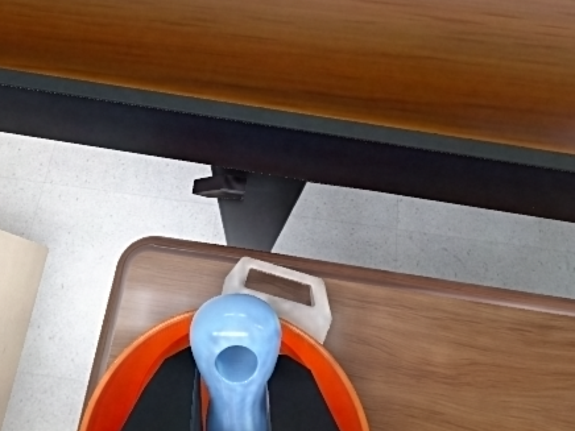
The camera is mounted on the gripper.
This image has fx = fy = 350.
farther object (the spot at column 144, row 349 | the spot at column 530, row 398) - the spot at column 530, row 398
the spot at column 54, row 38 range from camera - 6.2 cm
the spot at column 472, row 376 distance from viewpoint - 15.3 cm
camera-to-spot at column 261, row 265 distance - 11.2 cm
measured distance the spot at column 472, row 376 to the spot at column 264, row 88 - 14.6 cm
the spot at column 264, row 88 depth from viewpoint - 6.5 cm
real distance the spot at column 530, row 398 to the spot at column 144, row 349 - 15.2 cm
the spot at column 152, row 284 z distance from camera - 14.3 cm
